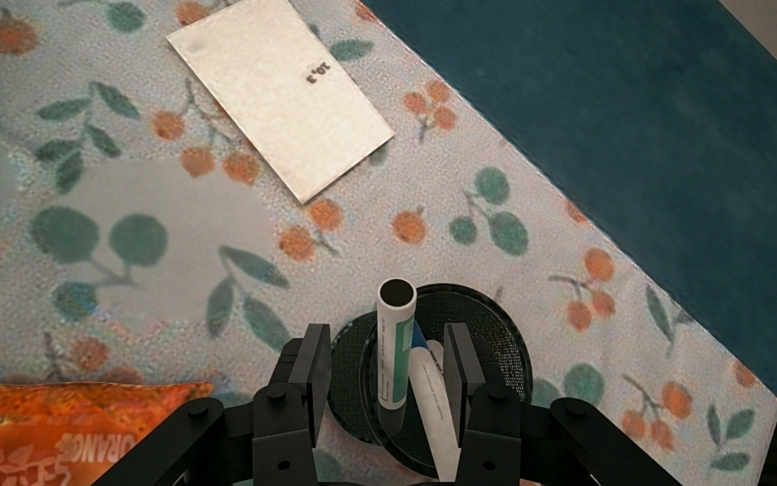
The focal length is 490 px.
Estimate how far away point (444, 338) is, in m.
0.17
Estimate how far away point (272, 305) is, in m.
0.31
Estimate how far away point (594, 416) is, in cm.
12.0
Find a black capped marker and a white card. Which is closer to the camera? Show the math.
Black capped marker: pixel (393, 354), depth ~ 22.0 cm
White card: pixel (253, 64), depth ~ 34.0 cm
Compare the depths: 22.0 < 34.0
Closer to the camera: black capped marker
